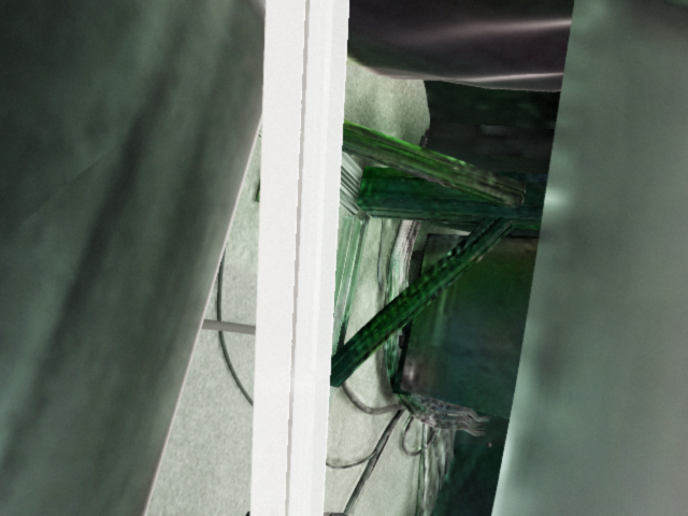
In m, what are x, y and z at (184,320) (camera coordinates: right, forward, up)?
(-0.088, 0.457, -0.035)

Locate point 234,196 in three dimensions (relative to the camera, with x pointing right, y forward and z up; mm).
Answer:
(-65, 495, 37)

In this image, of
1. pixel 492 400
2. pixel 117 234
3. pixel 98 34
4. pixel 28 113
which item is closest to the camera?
pixel 28 113

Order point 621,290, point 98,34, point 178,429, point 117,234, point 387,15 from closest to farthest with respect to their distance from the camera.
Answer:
point 98,34
point 117,234
point 621,290
point 387,15
point 178,429

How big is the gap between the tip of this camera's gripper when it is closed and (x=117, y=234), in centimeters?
31.3

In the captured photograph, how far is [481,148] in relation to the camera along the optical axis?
163.4 cm

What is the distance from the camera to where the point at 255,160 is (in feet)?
4.232

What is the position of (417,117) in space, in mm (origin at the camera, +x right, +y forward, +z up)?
(167, 1888, 318)

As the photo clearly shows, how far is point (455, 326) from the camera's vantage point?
1757 millimetres

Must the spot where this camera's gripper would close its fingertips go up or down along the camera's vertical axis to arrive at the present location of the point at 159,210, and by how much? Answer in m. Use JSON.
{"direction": "up", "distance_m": 0.059}

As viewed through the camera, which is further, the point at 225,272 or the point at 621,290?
the point at 225,272

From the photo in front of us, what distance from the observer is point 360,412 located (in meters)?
1.739

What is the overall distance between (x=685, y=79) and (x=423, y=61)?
0.742 m

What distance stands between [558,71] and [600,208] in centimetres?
76.9

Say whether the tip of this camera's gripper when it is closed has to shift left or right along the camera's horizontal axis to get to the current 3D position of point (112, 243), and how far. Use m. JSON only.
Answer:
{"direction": "left", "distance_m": 0.102}

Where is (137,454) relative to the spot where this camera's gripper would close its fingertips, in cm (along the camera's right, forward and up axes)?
(-10.2, 33.4, -6.7)

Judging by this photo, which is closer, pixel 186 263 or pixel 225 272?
pixel 186 263

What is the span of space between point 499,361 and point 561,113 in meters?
1.301

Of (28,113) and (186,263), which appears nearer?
(28,113)

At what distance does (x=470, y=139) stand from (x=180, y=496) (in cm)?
87.8

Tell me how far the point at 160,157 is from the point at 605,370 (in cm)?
24.1

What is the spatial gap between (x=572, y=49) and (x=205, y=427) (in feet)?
3.017

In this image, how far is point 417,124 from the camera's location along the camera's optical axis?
189.1 centimetres

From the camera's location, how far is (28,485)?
35.6cm

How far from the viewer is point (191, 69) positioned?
0.428m

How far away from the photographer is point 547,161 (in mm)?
1591

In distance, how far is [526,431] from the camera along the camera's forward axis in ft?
1.316
